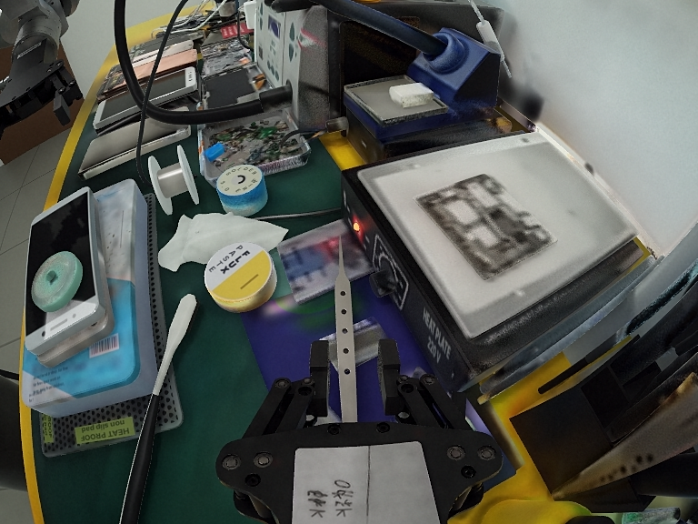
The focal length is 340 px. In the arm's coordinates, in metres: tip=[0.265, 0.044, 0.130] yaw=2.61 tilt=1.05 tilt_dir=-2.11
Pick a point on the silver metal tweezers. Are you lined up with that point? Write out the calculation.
Silver metal tweezers: at (341, 306)
Going straight down, the gripper lands at: (352, 379)
Gap right in the image ≈ -0.005 m
Gap up in the image ≈ 0.047 m
Image right, in the arm's axes = (cos(yaw), sin(yaw)) = (cos(2.61), sin(2.61)) = (-0.862, 0.507)
Image up, in the arm's axes = (-sin(yaw), cos(yaw)) = (-0.507, -0.862)
Move = gap right × image right + gap up × image up = -0.005 × (-0.862, 0.507) + 0.047 × (-0.507, -0.862) = (-0.020, -0.043) m
New position = tip + move = (0.265, 0.044) + (-0.020, -0.043) = (0.245, 0.001) m
Distance to move = √((-0.020)² + (-0.043)²) = 0.047 m
Lined up (within 0.02 m)? 0.047 ≥ 0.02, so no
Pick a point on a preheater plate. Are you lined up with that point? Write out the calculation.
Preheater plate: at (600, 244)
Going straight down, the gripper lands at: (352, 379)
Gap right in the image ≈ 0.172 m
Gap up in the image ≈ 0.063 m
Image right, in the arm's axes = (cos(yaw), sin(yaw)) = (cos(2.61), sin(2.61)) = (-0.862, 0.507)
Image up, in the arm's axes = (-sin(yaw), cos(yaw)) = (-0.507, -0.862)
Move = gap right × image right + gap up × image up = 0.172 × (-0.862, 0.507) + 0.063 × (-0.507, -0.862) = (-0.180, 0.033) m
New position = tip + move = (0.265, 0.044) + (-0.180, 0.033) = (0.085, 0.077) m
Distance to move = √((-0.180)² + 0.033²) = 0.183 m
Lined up (within 0.02 m)? 0.183 ≥ 0.02, so no
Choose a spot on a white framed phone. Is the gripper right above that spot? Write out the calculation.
White framed phone: at (176, 87)
Going straight down, the gripper lands at: (352, 379)
Gap right in the image ≈ -0.219 m
Gap up in the image ≈ 0.358 m
Image right, in the arm's axes = (cos(yaw), sin(yaw)) = (cos(2.61), sin(2.61)) = (-0.862, 0.507)
Image up, in the arm's axes = (-sin(yaw), cos(yaw)) = (-0.507, -0.862)
Move = gap right × image right + gap up × image up = -0.219 × (-0.862, 0.507) + 0.358 × (-0.507, -0.862) = (0.007, -0.420) m
New position = tip + move = (0.265, 0.044) + (0.007, -0.420) = (0.272, -0.376) m
Distance to move = √(0.007² + (-0.420)²) = 0.420 m
Lined up (within 0.02 m)? 0.420 ≥ 0.02, so no
